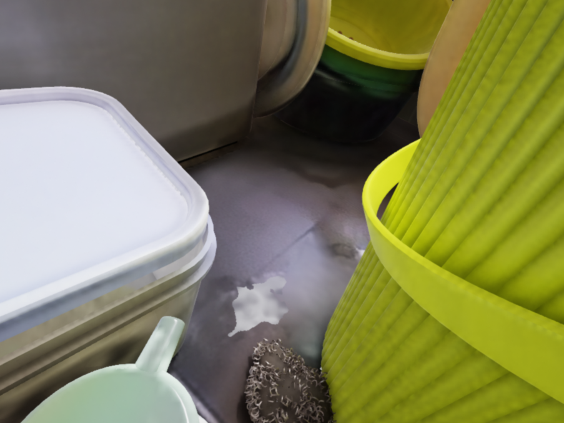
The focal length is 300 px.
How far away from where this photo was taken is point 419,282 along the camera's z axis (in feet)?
0.318

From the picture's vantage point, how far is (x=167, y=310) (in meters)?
0.169

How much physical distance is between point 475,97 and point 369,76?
41.0 cm

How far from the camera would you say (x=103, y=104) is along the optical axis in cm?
22.1

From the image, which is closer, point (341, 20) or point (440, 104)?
point (440, 104)

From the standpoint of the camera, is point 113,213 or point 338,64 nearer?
point 113,213

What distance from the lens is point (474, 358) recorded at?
0.098 metres

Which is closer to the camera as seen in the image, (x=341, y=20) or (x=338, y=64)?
(x=338, y=64)

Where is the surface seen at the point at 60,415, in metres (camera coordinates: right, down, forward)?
(-0.051, 0.047, 0.070)

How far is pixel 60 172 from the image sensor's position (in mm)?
167

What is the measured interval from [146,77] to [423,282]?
0.321 m

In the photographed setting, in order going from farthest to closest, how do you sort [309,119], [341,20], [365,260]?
[341,20]
[309,119]
[365,260]

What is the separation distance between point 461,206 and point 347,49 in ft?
1.304

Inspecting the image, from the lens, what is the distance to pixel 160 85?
32.6 cm

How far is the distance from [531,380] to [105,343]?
0.168 m

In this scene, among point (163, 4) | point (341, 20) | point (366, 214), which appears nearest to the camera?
point (366, 214)

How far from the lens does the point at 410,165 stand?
16.0 centimetres

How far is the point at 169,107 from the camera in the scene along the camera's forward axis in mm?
348

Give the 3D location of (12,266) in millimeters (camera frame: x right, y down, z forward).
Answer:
(-106, 22, 124)

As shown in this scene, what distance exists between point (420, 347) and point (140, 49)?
0.328 m

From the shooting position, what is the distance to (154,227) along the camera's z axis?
152 mm

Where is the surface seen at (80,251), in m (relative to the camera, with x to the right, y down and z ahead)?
(-0.087, 0.018, 0.134)

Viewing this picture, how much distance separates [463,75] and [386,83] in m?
0.399
